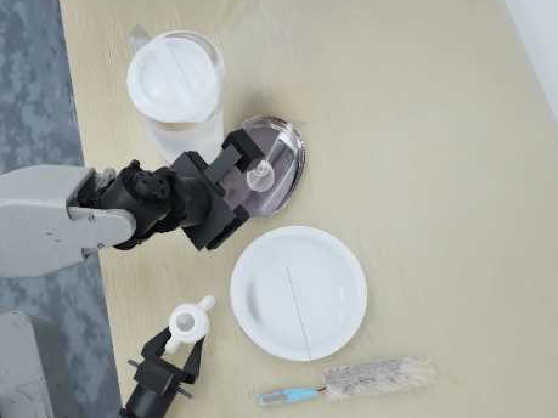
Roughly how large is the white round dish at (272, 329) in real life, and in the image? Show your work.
Real size ≈ 20.1 cm
Edges: (230, 293), (366, 293)
Size in pixels = 366 - 230 = 136 px
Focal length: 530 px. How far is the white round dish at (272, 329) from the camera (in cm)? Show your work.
Depth = focal length · real size / size in pixels = 530 · 20.1 / 136 = 78.3 cm
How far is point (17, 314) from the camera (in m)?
1.353
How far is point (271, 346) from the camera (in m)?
0.770
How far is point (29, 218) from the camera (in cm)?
49.5
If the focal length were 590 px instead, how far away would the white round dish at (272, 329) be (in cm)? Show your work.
Depth = focal length · real size / size in pixels = 590 · 20.1 / 136 = 87.2 cm
